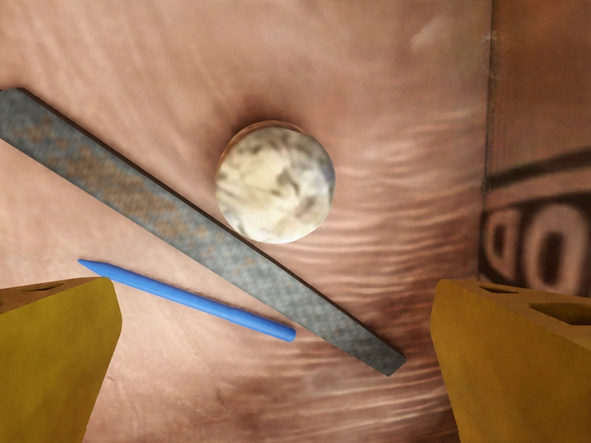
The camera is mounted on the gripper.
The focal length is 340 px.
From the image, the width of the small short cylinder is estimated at 2.1 inches.
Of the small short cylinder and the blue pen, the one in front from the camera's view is the small short cylinder.
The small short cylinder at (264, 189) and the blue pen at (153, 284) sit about 3.8 inches from each other.
